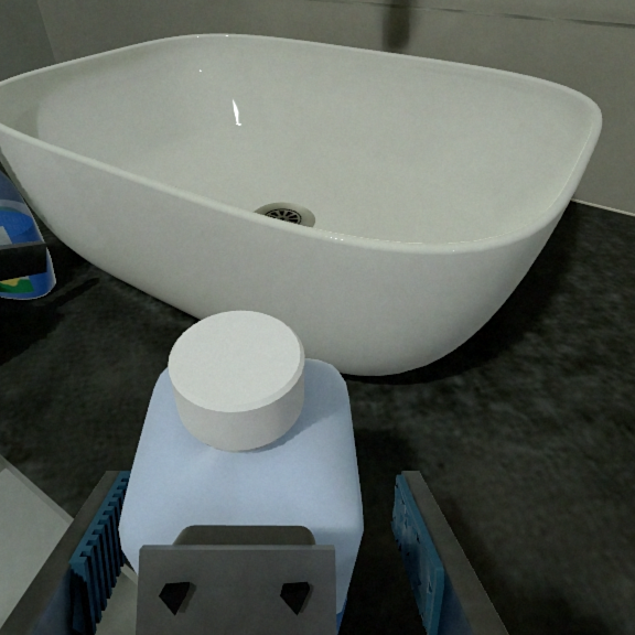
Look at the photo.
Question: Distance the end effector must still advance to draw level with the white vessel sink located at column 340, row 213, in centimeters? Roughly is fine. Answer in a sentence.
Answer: Counting only the direction the gripper points, the white vessel sink located at column 340, row 213 is ahead of the jaw tips by 32 centimeters.

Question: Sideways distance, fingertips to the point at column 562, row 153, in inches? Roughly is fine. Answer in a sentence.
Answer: To be in line with the point at column 562, row 153, the fingertips should slide 9 inches to the right.

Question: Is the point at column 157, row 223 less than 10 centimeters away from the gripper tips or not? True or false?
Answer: false

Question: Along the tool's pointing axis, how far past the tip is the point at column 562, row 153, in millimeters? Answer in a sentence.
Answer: Counting only the direction the gripper points, the point at column 562, row 153 is ahead of the jaw tips by 256 millimeters.

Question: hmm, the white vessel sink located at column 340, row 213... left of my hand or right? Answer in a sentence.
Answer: Relative to the gripper, the white vessel sink located at column 340, row 213 is on the right.

